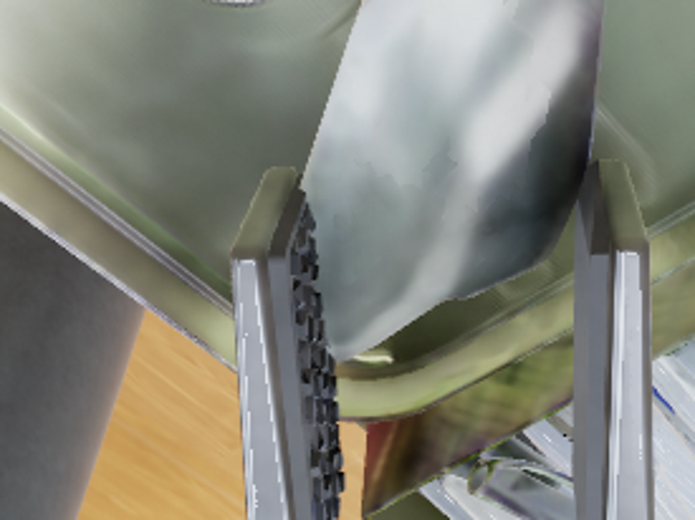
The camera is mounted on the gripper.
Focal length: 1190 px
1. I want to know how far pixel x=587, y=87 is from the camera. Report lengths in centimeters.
13.8 centimeters
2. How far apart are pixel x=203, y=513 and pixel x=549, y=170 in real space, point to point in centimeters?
150.2 centimeters
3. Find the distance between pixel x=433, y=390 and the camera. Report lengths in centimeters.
28.8 centimeters
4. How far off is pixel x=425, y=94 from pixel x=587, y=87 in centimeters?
1.9 centimeters
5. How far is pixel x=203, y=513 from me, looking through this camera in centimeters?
159.0 centimeters
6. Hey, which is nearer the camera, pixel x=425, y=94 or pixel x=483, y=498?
pixel x=425, y=94
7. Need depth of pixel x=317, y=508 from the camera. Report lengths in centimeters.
15.3 centimeters
